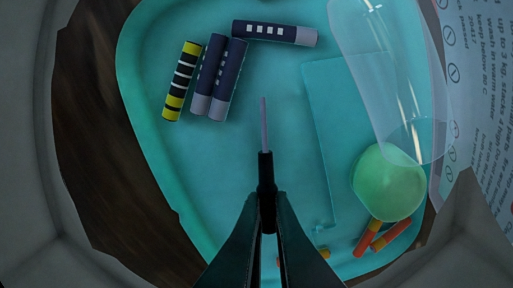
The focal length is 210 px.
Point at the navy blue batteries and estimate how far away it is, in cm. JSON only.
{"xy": [230, 73], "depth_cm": 10.2}
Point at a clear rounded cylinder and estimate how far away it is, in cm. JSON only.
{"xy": [412, 90], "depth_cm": 6.9}
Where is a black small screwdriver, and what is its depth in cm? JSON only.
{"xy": [268, 200], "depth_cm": 9.5}
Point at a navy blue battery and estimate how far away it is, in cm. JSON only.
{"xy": [199, 109], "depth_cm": 10.6}
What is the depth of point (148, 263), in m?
0.158
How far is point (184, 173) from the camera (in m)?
0.127
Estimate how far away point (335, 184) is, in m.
0.128
